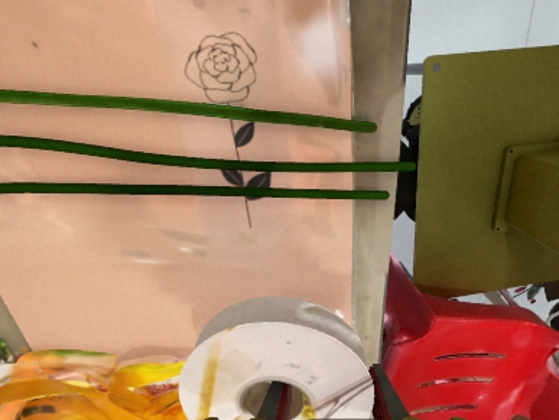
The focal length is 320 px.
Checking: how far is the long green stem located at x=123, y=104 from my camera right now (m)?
That's 0.21 meters.

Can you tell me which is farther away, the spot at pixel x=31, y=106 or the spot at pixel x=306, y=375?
The more distant is the spot at pixel x=31, y=106.

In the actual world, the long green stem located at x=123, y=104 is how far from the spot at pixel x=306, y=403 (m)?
About 0.21 meters apart.

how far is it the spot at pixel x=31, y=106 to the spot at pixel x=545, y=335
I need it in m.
Straight line: 0.82 meters.

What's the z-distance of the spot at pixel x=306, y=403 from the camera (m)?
Maybe 0.18 meters.

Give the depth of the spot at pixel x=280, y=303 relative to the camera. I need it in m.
It's 0.19 meters away.

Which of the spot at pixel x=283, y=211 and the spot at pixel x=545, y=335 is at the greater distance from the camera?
Probably the spot at pixel x=545, y=335.

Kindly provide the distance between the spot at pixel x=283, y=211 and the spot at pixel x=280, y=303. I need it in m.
The distance is about 0.08 meters.

